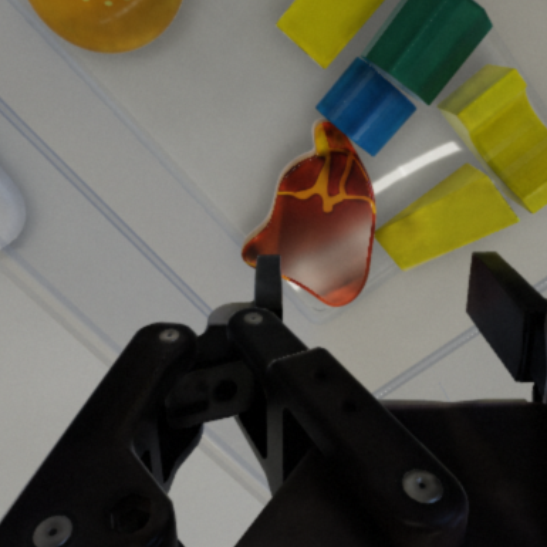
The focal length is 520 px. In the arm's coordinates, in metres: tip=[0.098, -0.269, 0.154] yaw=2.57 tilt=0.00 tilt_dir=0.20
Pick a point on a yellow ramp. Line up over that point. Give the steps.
Yellow ramp: pixel (458, 209)
Going straight down, the gripper lands at: (337, 195)
Error right in the image ≈ 0.056 m
Error up in the image ≈ -0.007 m
Image right, in the arm's axes = (cos(yaw), sin(yaw)) = (cos(2.57), sin(2.57)) = (-0.841, 0.541)
Image up, in the arm's axes = (-sin(yaw), cos(yaw)) = (-0.541, -0.841)
Move = error right · image right + error up · image up = 0.056 · (-0.841, 0.541) + (-0.007) · (-0.541, -0.841) = (-0.043, 0.036) m
New position = tip + move = (0.098, -0.269) + (-0.043, 0.036) = (0.055, -0.233) m
Length of the move = √((-0.043)² + 0.036²) = 0.056 m
Lined up before moving (within 0.02 m)? 0.056 ≥ 0.02, so no
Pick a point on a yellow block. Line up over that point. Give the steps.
Yellow block: pixel (317, 7)
Going straight down, the gripper lands at: (337, 195)
Error right in the image ≈ -0.011 m
Error up in the image ≈ 0.082 m
Image right, in the arm's axes = (cos(yaw), sin(yaw)) = (cos(2.57), sin(2.57)) = (-0.841, 0.541)
Image up, in the arm's axes = (-sin(yaw), cos(yaw)) = (-0.541, -0.841)
Move = error right · image right + error up · image up = -0.011 · (-0.841, 0.541) + 0.082 · (-0.541, -0.841) = (-0.035, -0.075) m
New position = tip + move = (0.098, -0.269) + (-0.035, -0.075) = (0.063, -0.344) m
Length of the move = √((-0.035)² + (-0.075)²) = 0.083 m
Lined up before moving (within 0.02 m)? 0.083 ≥ 0.02, so no
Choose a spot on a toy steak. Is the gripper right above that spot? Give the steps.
Toy steak: pixel (314, 249)
Going straight down, the gripper lands at: (337, 195)
Error right in the image ≈ -0.010 m
Error up in the image ≈ -0.028 m
Image right, in the arm's axes = (cos(yaw), sin(yaw)) = (cos(2.57), sin(2.57)) = (-0.841, 0.541)
Image up, in the arm's axes = (-sin(yaw), cos(yaw)) = (-0.541, -0.841)
Move = error right · image right + error up · image up = -0.010 · (-0.841, 0.541) + (-0.028) · (-0.541, -0.841) = (0.024, 0.018) m
New position = tip + move = (0.098, -0.269) + (0.024, 0.018) = (0.122, -0.251) m
Length of the move = √(0.024² + 0.018²) = 0.030 m
Lined up (within 0.02 m)? 0.030 ≥ 0.02, so no
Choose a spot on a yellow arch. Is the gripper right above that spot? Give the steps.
Yellow arch: pixel (510, 131)
Going straight down, the gripper lands at: (337, 195)
Error right in the image ≈ 0.076 m
Error up in the image ≈ 0.030 m
Image right, in the arm's axes = (cos(yaw), sin(yaw)) = (cos(2.57), sin(2.57)) = (-0.841, 0.541)
Image up, in the arm's axes = (-sin(yaw), cos(yaw)) = (-0.541, -0.841)
Move = error right · image right + error up · image up = 0.076 · (-0.841, 0.541) + 0.030 · (-0.541, -0.841) = (-0.080, 0.016) m
New position = tip + move = (0.098, -0.269) + (-0.080, 0.016) = (0.018, -0.253) m
Length of the move = √((-0.080)² + 0.016²) = 0.082 m
Lined up (within 0.02 m)? 0.082 ≥ 0.02, so no
